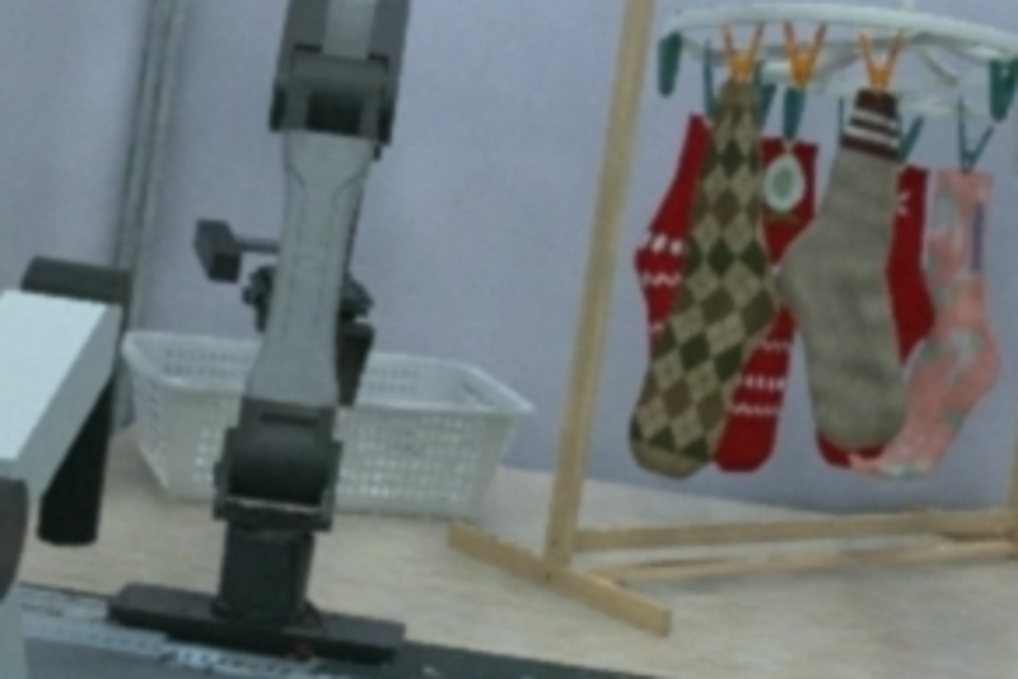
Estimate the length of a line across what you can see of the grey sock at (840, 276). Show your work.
Real size: about 23.8 cm
Endpoints: (836, 151), (846, 451)
Size in the image = sqrt((846 - 836)^2 + (451 - 151)^2) = 300 px
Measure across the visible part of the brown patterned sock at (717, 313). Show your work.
Real size: about 27.5 cm
Endpoints: (674, 478), (760, 154)
Size in the image = sqrt((760 - 674)^2 + (478 - 154)^2) = 335 px
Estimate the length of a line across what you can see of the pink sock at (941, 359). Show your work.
Real size: about 27.5 cm
Endpoints: (905, 479), (989, 201)
Size in the image = sqrt((989 - 905)^2 + (479 - 201)^2) = 290 px
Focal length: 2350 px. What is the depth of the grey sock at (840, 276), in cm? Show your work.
Distance = focal length * real size / size in the image = 2350 * 23.8 / 300 = 186.4 cm
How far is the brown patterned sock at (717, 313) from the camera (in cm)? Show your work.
Distance = focal length * real size / size in the image = 2350 * 27.5 / 335 = 192.9 cm
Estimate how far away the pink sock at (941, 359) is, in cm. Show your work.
Distance = focal length * real size / size in the image = 2350 * 27.5 / 290 = 222.8 cm
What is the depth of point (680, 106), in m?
2.406
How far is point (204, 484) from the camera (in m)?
2.012
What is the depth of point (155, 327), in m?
2.424
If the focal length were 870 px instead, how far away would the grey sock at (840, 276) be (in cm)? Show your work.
Distance = focal length * real size / size in the image = 870 * 23.8 / 300 = 69.0 cm
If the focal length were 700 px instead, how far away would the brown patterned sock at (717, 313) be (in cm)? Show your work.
Distance = focal length * real size / size in the image = 700 * 27.5 / 335 = 57.5 cm
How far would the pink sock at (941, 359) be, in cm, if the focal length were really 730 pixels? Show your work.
Distance = focal length * real size / size in the image = 730 * 27.5 / 290 = 69.2 cm
